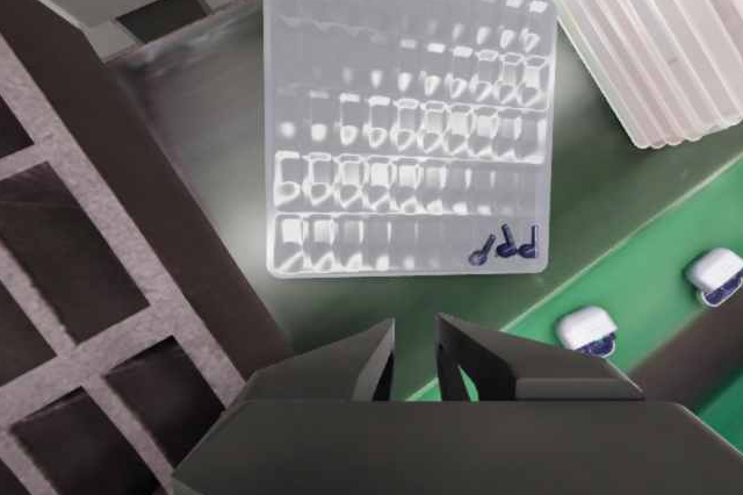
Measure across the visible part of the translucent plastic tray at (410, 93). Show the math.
Physical span ≈ 25.2 cm
Edge pixels: (264, 119), (553, 115)
Span in pixels = √((553 − 264)² + (119 − 115)²) = 289 px
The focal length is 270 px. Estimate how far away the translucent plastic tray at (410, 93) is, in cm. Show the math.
Distance from the camera = focal length × physical span / span in pixels = 270 × 25.2 / 289 = 23.5 cm
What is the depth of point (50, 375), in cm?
14.3
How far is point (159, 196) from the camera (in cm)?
17.9
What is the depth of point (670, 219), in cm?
32.0
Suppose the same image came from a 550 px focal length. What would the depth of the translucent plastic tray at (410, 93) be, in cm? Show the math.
Distance from the camera = focal length × physical span / span in pixels = 550 × 25.2 / 289 = 48.0 cm
